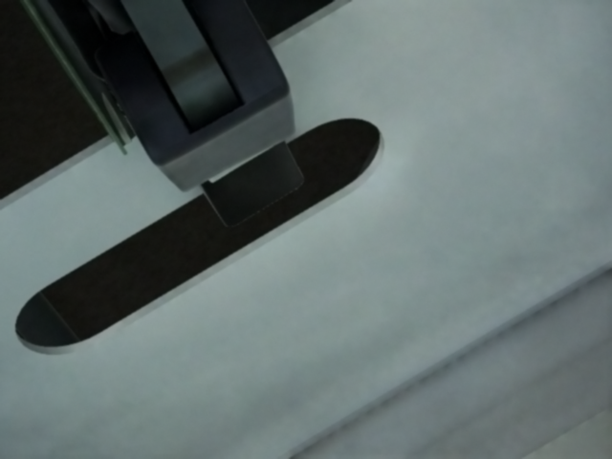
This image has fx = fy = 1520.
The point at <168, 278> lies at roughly 2031mm from the camera.
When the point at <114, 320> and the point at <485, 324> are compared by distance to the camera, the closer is the point at <485, 324>.
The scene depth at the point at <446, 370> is 463mm.
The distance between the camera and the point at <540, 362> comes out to 454mm.
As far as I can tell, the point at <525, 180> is 411mm from the camera.
